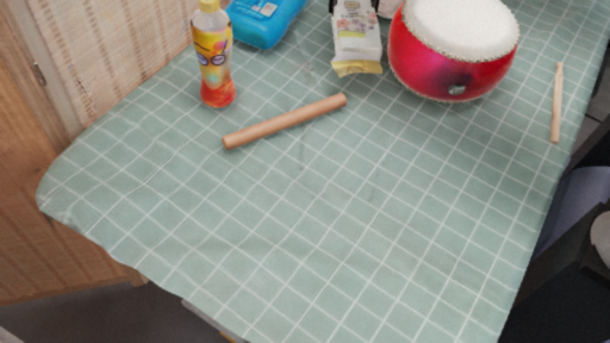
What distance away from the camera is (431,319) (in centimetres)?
68.5

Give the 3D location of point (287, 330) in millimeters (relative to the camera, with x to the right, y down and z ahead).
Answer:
(-24, 218, 662)

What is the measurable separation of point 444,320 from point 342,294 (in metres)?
0.149

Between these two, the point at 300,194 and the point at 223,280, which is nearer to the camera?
the point at 223,280

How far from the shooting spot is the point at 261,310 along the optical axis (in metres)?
0.676

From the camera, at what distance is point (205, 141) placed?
0.838 meters

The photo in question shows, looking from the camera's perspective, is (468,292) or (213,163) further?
(213,163)

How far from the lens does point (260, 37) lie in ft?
3.074

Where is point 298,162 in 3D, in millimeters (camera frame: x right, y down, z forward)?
(-11, -15, 829)

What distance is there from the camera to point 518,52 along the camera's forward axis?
3.389ft

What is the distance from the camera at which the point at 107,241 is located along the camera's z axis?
2.340 feet

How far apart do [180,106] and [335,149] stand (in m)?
0.292

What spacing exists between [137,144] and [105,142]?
0.175 ft

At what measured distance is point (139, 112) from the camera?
2.798 ft

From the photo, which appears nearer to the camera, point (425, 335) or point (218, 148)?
point (425, 335)

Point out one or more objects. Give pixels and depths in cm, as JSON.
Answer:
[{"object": "drink bottle", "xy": [211, 52], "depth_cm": 77.1}, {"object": "brown wooden rolling pin", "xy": [230, 142], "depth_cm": 81.5}, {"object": "red drum", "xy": [485, 37], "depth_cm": 85.6}]

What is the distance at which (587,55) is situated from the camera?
1.040 m

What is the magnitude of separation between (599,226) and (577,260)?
0.064 meters
